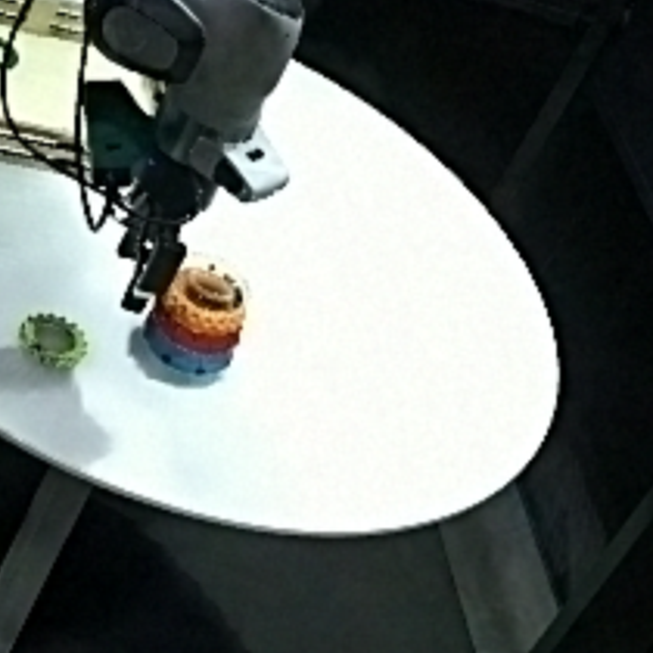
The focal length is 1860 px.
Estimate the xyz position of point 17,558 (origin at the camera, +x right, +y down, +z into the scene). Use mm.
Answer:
(-397, 298, 2392)

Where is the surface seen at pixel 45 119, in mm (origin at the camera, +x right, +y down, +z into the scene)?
(-317, -233, 2112)

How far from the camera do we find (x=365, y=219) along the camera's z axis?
7.349 feet

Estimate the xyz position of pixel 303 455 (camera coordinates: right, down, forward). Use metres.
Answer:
(-0.023, 0.129, 1.858)

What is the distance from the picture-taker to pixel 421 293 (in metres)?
2.17

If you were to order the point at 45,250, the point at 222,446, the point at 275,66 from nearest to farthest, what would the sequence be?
the point at 275,66
the point at 222,446
the point at 45,250

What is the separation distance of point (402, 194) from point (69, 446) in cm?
73.1

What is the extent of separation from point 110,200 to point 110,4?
168mm

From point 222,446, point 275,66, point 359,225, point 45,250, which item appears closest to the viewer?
point 275,66

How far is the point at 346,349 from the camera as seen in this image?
2024mm

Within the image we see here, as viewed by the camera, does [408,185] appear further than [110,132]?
Yes

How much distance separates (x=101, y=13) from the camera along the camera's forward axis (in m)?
1.58

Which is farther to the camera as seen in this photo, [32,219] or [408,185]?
[408,185]

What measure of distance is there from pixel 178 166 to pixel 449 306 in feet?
1.94

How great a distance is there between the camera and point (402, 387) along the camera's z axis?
2014 millimetres

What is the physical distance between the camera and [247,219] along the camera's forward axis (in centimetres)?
213.5

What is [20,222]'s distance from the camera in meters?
1.96

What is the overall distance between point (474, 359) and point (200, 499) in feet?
1.57

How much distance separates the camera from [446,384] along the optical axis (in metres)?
2.05

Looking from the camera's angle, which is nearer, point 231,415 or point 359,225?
point 231,415

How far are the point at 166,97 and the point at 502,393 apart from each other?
0.62 m

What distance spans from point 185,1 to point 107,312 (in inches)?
16.83

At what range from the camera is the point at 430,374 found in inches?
80.84
